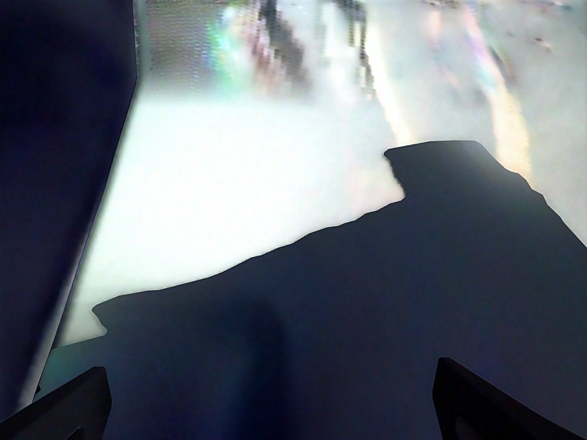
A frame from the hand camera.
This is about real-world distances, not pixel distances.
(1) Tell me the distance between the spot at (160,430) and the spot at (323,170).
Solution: Roughly 15.6 cm in a straight line.
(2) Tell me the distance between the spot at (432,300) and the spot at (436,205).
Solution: Roughly 6.0 cm in a straight line.
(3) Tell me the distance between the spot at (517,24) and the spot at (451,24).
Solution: Roughly 5.5 cm in a straight line.
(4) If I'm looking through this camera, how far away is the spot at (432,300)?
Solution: I'd say 19.4 cm.
